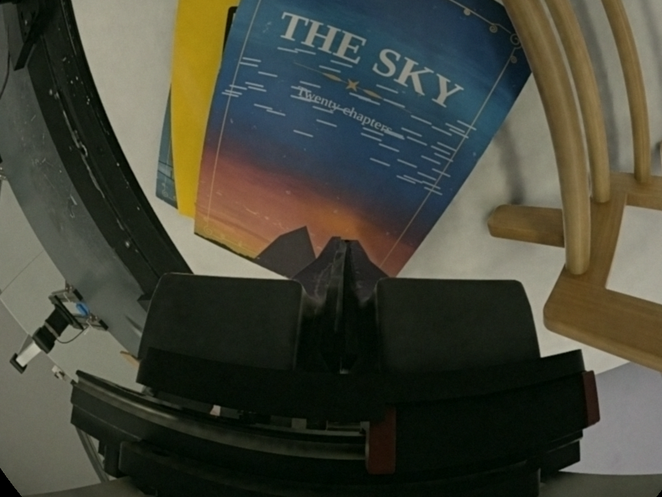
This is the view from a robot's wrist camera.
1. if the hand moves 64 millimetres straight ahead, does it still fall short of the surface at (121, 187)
Yes.
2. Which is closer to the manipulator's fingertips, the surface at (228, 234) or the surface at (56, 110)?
The surface at (228, 234).
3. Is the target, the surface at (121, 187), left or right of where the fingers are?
Left.
